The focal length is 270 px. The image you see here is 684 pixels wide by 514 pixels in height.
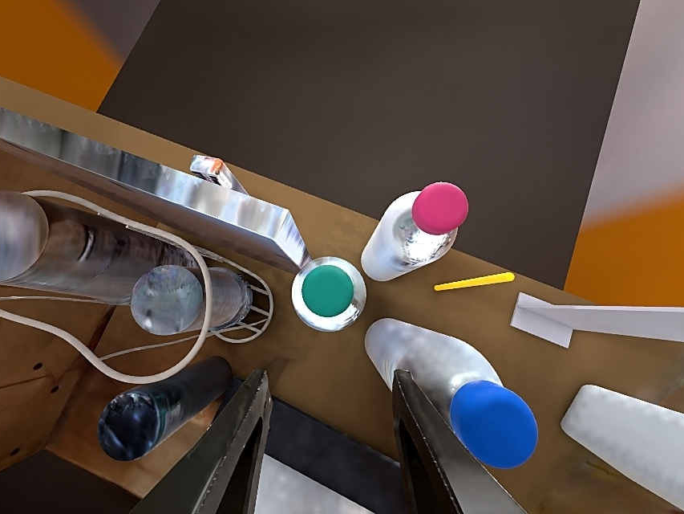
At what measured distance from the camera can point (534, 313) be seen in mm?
327

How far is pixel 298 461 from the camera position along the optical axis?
0.29 meters

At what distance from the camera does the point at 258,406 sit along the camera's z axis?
8.2 centimetres

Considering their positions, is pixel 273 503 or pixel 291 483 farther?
pixel 291 483

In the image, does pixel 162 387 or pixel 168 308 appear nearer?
pixel 168 308

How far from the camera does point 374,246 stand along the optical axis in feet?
0.76

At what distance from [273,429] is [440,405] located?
0.766 feet

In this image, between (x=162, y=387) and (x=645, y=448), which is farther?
(x=645, y=448)

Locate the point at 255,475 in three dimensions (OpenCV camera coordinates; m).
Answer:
(-0.026, 0.065, 0.080)

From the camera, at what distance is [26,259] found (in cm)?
13.1

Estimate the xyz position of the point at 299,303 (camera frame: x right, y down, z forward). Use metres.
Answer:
(-0.027, 0.028, 0.165)

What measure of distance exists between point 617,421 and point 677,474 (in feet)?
0.18

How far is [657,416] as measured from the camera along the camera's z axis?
0.803ft

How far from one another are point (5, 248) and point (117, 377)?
8.9 centimetres

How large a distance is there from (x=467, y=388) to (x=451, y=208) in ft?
0.28

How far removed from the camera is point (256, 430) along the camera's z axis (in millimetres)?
85

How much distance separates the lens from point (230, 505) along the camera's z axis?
74mm
